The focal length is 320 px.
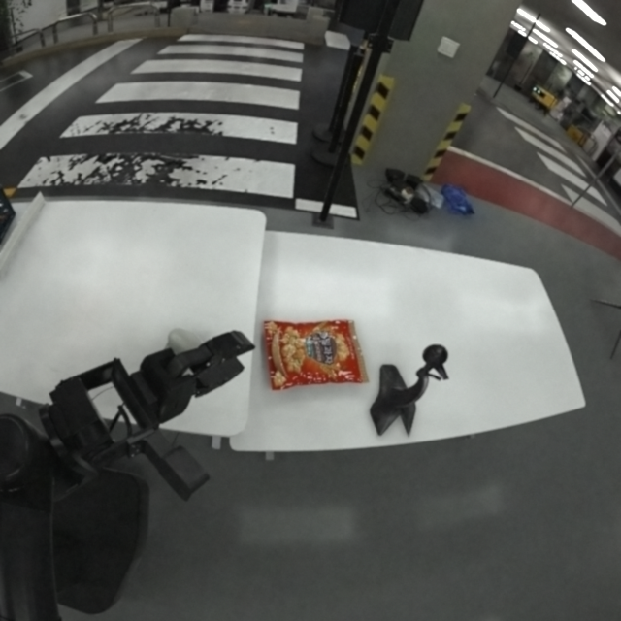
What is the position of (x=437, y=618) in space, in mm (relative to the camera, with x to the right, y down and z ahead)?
(603, 1466, 920)

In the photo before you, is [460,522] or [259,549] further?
[460,522]

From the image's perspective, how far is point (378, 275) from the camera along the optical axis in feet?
2.913

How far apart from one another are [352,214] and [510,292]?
1.296 metres

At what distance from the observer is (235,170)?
2.074m

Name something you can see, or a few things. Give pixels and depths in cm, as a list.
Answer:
- black scanner stand (402, 396): 65.8 cm
- white divider strip (6, 261): 60.3 cm
- red-orange snack bag (323, 359): 67.5 cm

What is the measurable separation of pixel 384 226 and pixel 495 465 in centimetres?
164.3

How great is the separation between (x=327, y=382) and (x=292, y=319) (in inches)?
7.10

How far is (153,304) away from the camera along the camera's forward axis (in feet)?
2.167

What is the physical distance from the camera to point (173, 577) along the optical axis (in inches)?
34.45

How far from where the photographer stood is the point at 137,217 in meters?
0.772

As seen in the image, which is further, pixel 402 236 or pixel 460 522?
pixel 402 236

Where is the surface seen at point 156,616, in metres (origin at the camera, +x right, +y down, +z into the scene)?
(-0.627, 1.247, 0.756)

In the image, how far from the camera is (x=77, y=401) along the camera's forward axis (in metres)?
0.259

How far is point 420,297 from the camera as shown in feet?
2.886

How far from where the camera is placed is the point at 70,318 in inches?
23.39

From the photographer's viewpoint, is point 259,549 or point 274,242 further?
point 259,549

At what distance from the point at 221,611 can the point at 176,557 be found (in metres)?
0.301
